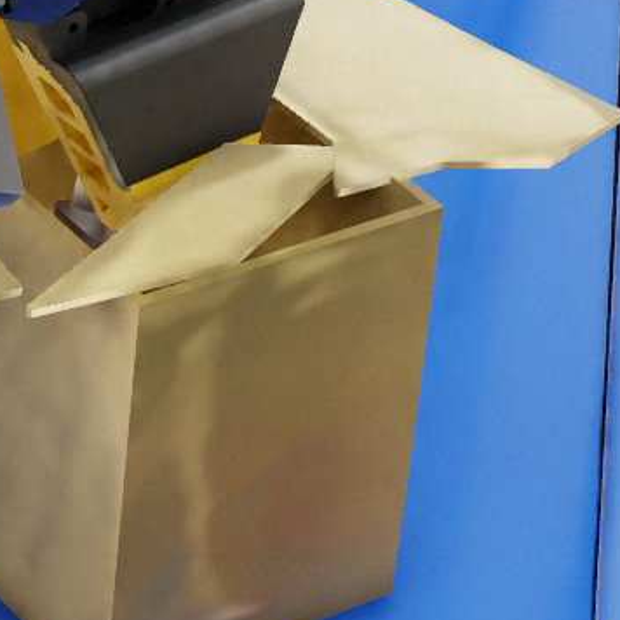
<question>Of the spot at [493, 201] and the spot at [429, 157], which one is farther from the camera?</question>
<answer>the spot at [493, 201]</answer>
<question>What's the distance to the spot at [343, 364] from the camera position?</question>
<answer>roughly 34.0 inches</answer>
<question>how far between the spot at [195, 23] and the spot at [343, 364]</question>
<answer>roughly 3.2 inches</answer>
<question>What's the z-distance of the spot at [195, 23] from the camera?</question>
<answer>roughly 33.3 inches</answer>
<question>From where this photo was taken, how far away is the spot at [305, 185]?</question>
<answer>roughly 33.8 inches</answer>
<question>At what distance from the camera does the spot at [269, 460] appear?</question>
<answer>roughly 34.1 inches</answer>
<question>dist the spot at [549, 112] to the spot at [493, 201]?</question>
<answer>roughly 6.0 inches</answer>
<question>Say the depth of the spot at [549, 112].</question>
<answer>roughly 35.6 inches</answer>
